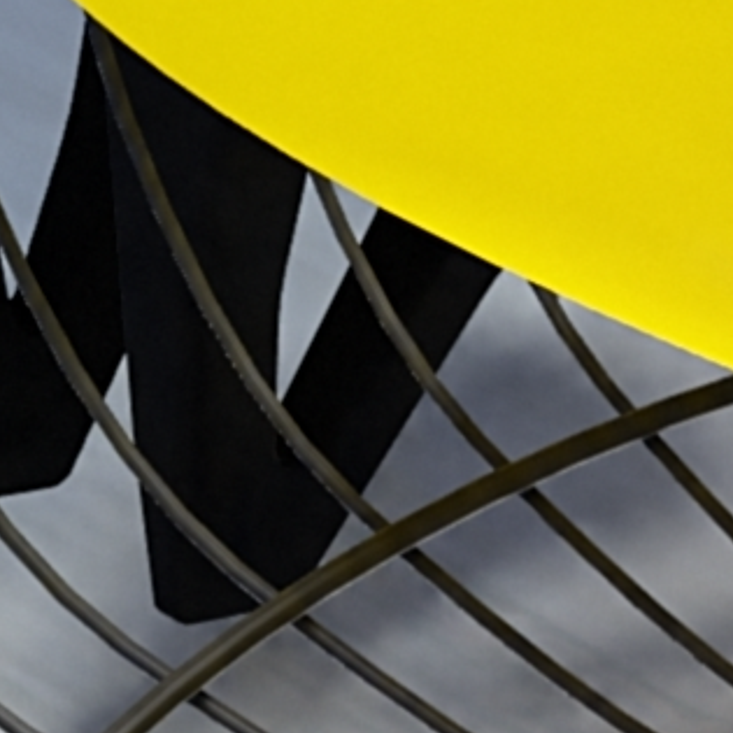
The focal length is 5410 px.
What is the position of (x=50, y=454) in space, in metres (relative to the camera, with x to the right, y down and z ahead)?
(-0.027, 0.008, 0.463)

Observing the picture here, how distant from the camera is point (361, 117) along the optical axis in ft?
0.981

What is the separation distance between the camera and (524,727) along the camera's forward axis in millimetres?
473

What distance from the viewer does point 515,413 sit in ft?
1.698

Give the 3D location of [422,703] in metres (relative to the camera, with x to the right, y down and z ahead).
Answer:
(0.003, 0.021, 0.338)

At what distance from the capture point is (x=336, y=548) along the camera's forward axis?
1.636 feet

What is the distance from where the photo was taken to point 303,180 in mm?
414

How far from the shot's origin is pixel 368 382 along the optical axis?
43.9 cm

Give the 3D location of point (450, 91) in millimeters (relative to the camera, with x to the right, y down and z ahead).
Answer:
(5, -16, 307)

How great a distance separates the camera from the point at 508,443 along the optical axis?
0.513 m

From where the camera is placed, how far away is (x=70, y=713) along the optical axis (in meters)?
0.477

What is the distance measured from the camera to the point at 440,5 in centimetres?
31.7
